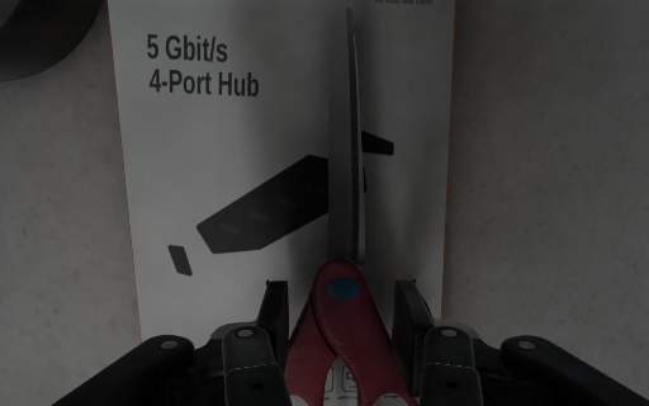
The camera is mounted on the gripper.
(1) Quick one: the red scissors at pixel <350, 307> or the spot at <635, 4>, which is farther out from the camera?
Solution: I'd go with the spot at <635, 4>.
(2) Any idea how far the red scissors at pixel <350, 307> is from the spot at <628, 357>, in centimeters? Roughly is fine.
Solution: Approximately 17 cm.
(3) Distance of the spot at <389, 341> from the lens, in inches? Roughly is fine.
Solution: Approximately 6 in.
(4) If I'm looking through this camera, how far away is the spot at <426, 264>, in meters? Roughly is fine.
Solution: The depth is 0.19 m.
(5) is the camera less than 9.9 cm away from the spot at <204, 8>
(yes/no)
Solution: No.
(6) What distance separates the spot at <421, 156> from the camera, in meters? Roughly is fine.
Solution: About 0.18 m from the camera.
